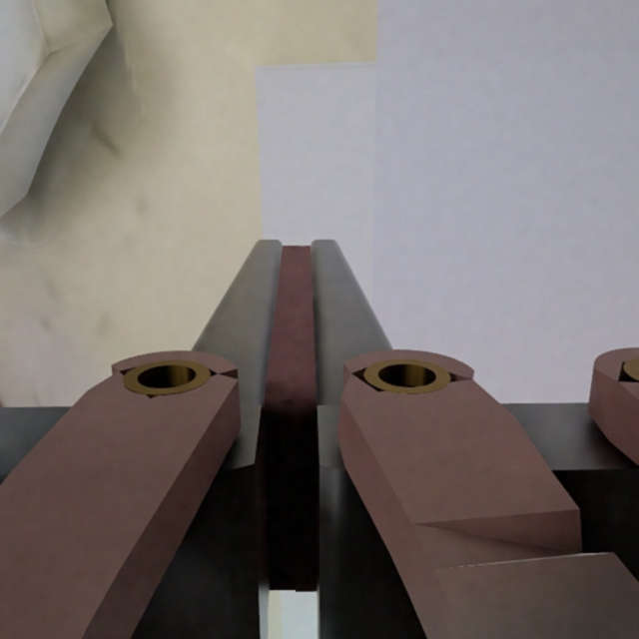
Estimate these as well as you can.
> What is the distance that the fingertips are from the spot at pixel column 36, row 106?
11.3 centimeters
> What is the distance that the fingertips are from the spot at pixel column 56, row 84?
11.1 centimeters
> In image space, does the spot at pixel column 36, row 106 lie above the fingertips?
yes
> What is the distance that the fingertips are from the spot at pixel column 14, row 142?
12.1 centimeters
